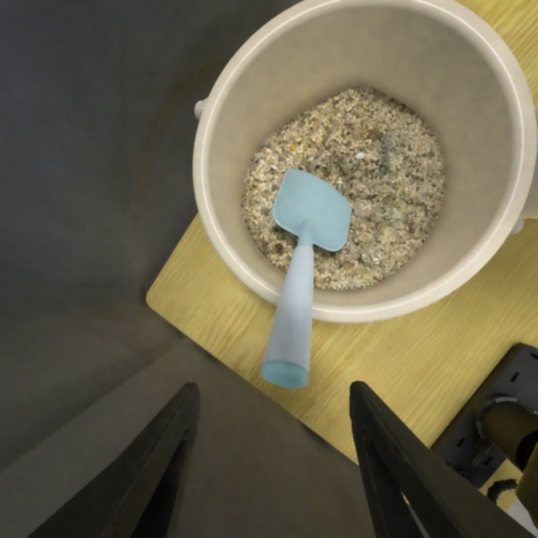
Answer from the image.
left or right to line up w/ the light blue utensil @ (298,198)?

right

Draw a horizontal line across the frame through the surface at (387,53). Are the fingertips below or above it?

Below

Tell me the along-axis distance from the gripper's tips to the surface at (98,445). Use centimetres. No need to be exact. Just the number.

3

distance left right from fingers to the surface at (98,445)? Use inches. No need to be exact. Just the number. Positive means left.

5

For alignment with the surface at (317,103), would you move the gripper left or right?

right

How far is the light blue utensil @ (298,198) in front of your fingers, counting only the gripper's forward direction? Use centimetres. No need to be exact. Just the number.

16

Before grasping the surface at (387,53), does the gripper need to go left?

No

